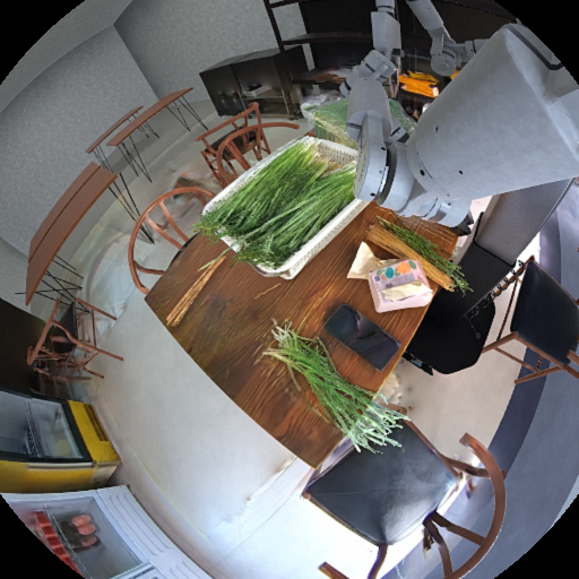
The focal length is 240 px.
**Question:** Nearer to camera: the black phone at (351, 333), or the spot at pixel (467, 169)?
**Answer:** The nearer to the camera, of the black phone at (351, 333) and the spot at pixel (467, 169), is the spot at pixel (467, 169).

**Question:** The white plastic basket at (305, 251) is how far from the camera?
**Answer:** The white plastic basket at (305, 251) appears at a camera distance of 483 millimetres.

**Question:** What's the z-distance of the chair at (399, 508) from the camera?
**Answer:** The depth at the chair at (399, 508) is 505 millimetres.

